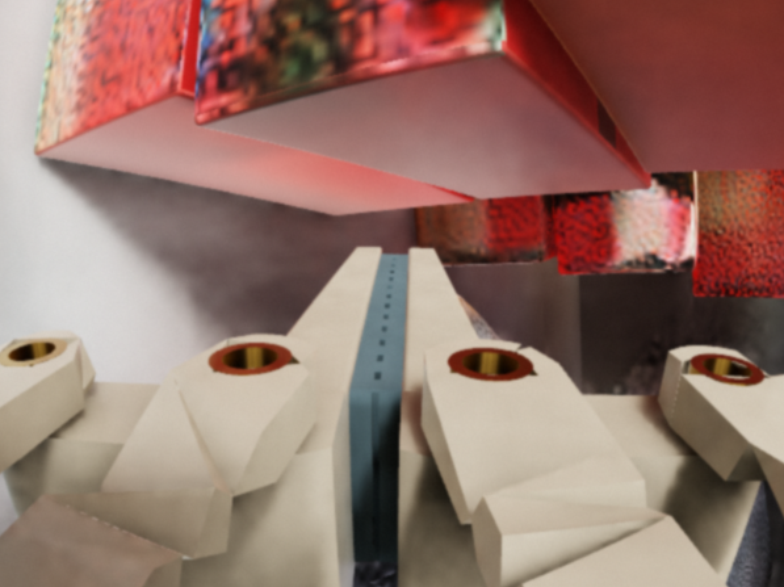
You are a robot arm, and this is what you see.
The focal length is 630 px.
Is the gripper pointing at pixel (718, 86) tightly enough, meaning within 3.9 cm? No.
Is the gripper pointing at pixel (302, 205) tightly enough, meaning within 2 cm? No.
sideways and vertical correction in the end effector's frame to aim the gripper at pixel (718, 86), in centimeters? Right: 5.8 cm / up: 4.0 cm.
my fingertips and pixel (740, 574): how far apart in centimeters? 29.9 cm.
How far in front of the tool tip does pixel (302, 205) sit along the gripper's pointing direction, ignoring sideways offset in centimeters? 10.6 cm.
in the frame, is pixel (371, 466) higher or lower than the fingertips Lower.
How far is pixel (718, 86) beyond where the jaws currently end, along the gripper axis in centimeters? 0.7 cm.
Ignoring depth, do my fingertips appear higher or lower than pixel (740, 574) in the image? Higher.
